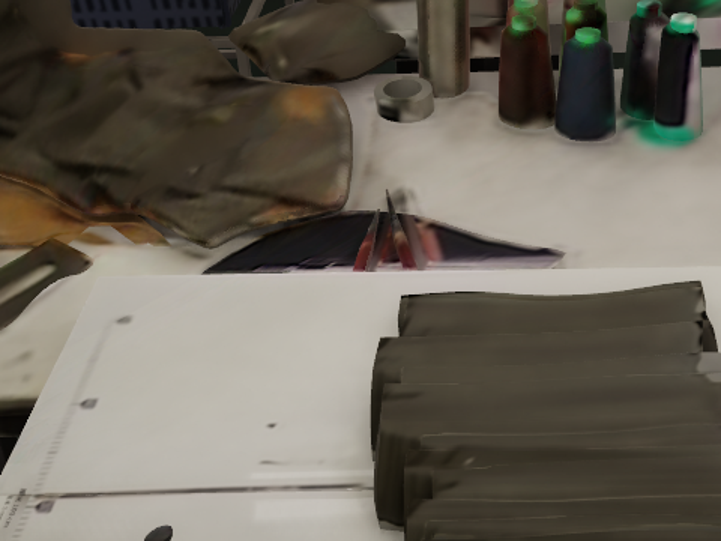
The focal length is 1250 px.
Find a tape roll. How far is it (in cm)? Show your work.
Pixel: (400, 95)
Opposite edges: (375, 104), (432, 95)
Apparent size = sqrt((432 - 375)^2 + (104 - 95)^2) = 58 px
Physical size: about 6.2 cm
Distance from the camera = focal length * physical size / apparent size = 1250 * 6.2 / 58 = 133.6 cm
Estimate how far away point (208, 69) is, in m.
1.314
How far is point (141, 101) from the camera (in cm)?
125.1
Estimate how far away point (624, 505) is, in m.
0.701
